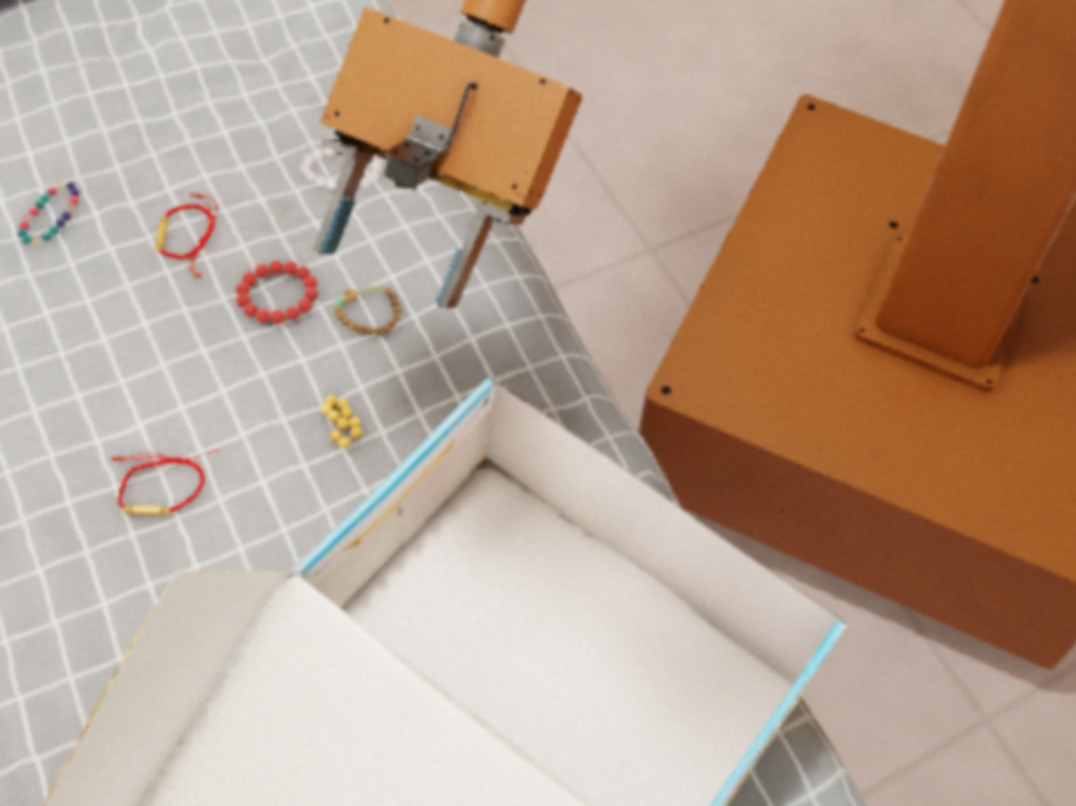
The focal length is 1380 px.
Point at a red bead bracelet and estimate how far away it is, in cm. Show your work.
Position in the image: (261, 272)
Edge pixels: (236, 291), (318, 291)
Span in the image = 318 − 236 = 82 px
Real span ≈ 7.7 cm
Depth = focal length × real span / span in the image = 1380 × 7.7 / 82 = 129.6 cm
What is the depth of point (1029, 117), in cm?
133.4
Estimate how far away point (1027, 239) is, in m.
1.448
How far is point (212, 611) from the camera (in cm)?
93.4
